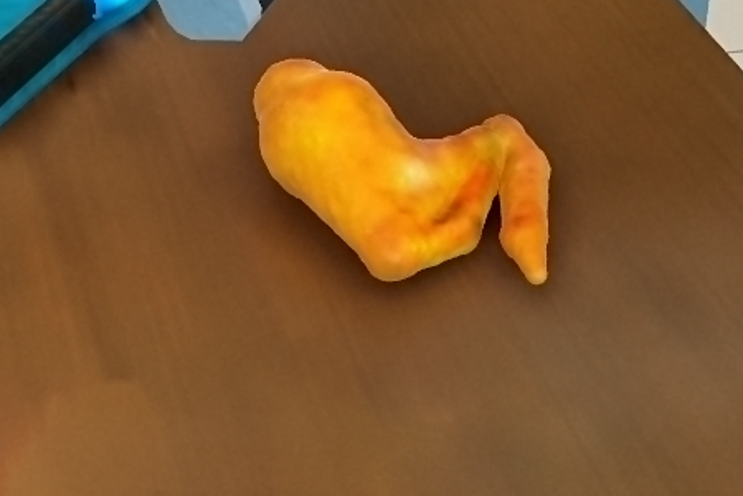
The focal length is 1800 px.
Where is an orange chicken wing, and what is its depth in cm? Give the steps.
Location: (344, 161)
Edge pixels: (259, 146), (547, 226)
Size in pixels = √((547 - 259)² + (226 - 146)²) = 299 px
Real size ≈ 6.0 cm
Distance from the camera = focal length × real size / size in pixels = 1800 × 6.0 / 299 = 36.1 cm
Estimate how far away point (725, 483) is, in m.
0.301
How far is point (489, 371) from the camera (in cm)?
32.4
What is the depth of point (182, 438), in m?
0.307
